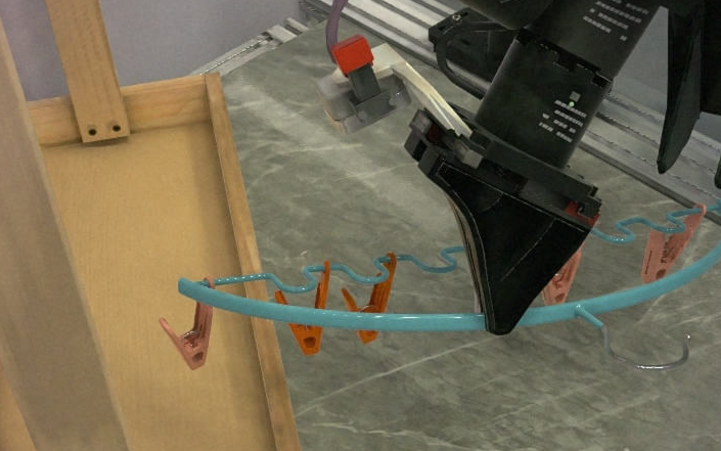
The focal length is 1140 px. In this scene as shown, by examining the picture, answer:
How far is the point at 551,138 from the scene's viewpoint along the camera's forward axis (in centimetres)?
59.6

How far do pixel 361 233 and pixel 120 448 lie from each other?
0.45 meters

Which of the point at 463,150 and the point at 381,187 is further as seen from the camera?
the point at 381,187

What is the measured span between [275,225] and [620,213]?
1.024 feet

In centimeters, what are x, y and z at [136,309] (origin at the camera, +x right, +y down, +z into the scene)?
(-18.8, 7.0, 95.4)

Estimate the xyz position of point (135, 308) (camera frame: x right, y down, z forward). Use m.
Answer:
(-0.189, 0.069, 0.955)

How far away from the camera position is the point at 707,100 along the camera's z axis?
30.80 inches

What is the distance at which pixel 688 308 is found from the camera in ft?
3.08

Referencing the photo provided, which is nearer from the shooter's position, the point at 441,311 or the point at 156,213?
the point at 441,311

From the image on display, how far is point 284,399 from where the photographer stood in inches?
32.25

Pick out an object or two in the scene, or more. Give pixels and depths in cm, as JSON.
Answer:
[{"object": "blue hanger", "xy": [283, 312], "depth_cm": 65.7}]

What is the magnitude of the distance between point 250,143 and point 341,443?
37.1cm

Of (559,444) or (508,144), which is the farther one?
(559,444)

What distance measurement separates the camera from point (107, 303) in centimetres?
96.1

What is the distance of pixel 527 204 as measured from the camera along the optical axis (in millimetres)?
608

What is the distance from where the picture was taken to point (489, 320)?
0.65 m

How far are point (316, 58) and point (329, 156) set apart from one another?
6.50 inches

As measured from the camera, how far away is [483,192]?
602 millimetres
